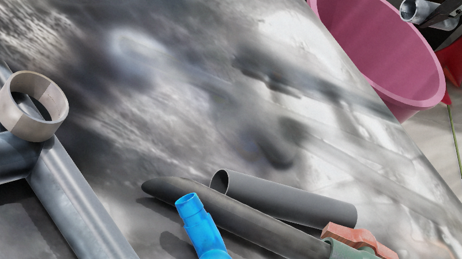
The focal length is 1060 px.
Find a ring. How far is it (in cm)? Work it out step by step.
Location: (57, 110)
Endpoints: (2, 87), (59, 125)
Size in the image = √((59 - 2)² + (125 - 87)²) = 69 px
Actual size ≈ 4.3 cm
Distance from the camera = focal length · actual size / size in the image = 1060 · 4.3 / 69 = 66.1 cm
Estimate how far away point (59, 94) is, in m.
0.687
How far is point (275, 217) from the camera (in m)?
0.805
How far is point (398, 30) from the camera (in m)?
1.252
